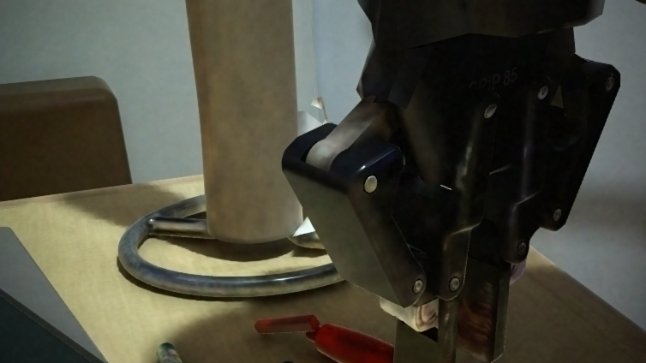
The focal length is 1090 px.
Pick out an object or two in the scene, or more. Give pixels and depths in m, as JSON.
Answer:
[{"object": "red pen clip", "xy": [307, 320], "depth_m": 0.406}, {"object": "green white pencil", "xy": [165, 360], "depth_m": 0.399}, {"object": "silver holder", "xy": [128, 250], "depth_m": 0.502}]

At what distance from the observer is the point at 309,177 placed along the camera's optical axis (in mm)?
297

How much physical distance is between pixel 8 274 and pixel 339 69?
1124 mm

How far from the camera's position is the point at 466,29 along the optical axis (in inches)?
11.35

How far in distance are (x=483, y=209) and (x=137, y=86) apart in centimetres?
109.9

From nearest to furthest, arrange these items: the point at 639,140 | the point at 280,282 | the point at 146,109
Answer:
the point at 280,282
the point at 146,109
the point at 639,140

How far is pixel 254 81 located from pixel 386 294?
17.6 centimetres

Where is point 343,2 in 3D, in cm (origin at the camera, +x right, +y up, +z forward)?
(2.9, 25.2, 152.6)

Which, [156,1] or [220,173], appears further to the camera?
[156,1]

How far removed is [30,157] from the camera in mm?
1285

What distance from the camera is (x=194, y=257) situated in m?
0.515

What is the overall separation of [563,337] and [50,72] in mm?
1046

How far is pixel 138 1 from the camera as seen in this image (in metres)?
1.352

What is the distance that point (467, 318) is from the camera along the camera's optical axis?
377 mm

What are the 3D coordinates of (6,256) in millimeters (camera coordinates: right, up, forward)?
(-139, -33, 478)

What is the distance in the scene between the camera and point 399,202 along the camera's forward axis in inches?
13.34

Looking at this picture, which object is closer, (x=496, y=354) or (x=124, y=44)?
(x=496, y=354)

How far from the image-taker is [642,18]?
65.43 inches
